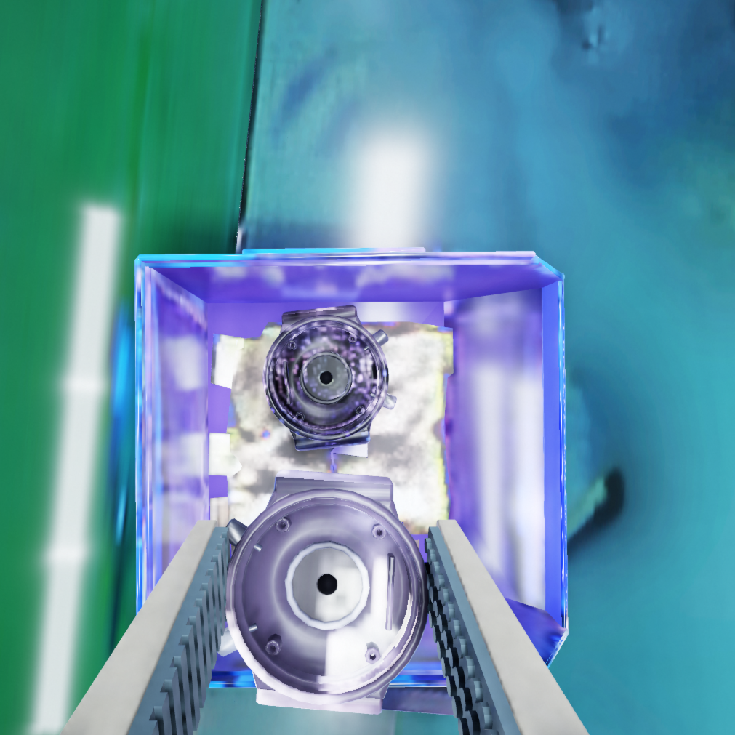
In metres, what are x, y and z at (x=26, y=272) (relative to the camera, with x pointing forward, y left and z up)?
(0.178, 0.131, 0.036)

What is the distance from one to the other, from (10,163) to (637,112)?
0.790 feet

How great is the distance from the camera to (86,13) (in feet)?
0.600

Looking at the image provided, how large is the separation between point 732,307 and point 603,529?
0.320 ft

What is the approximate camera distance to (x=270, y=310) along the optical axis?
0.596ft

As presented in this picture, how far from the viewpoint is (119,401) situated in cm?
17.9

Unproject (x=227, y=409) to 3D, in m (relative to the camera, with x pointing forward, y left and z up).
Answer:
(0.179, 0.053, -0.016)

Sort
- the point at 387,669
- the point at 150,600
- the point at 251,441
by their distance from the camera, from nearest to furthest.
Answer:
the point at 150,600
the point at 387,669
the point at 251,441

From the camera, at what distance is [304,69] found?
189mm

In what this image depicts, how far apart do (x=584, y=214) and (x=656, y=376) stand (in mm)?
68

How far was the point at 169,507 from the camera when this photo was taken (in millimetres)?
134

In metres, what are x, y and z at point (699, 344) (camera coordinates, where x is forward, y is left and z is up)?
(0.197, -0.125, 0.008)

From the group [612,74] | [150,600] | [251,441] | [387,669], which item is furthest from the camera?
[612,74]

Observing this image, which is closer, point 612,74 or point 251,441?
point 251,441

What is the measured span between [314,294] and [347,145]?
0.212 ft

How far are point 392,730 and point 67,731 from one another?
163 millimetres

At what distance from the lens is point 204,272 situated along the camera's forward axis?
0.130 m

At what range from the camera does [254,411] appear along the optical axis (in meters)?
0.178

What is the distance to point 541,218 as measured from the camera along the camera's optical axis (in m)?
0.194

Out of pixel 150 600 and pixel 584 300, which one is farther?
pixel 584 300

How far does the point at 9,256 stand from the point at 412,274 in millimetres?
155

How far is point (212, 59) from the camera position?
0.186 m

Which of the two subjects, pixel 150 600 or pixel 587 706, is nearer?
pixel 150 600
